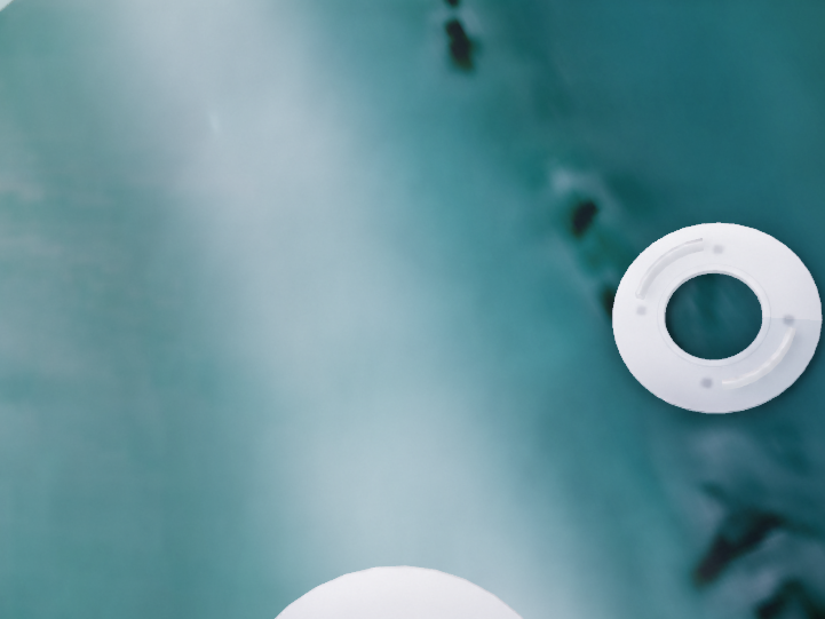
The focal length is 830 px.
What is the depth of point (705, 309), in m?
0.199
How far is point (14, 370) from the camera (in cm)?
27.4
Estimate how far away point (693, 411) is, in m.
0.195
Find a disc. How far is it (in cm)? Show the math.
Location: (704, 248)
Edges: (717, 223), (717, 413)
Apparent span = 413 - 223 = 190 px
Actual span ~ 4.6 cm
Depth = focal length * actual span / apparent span = 830 * 4.6 / 190 = 20.1 cm
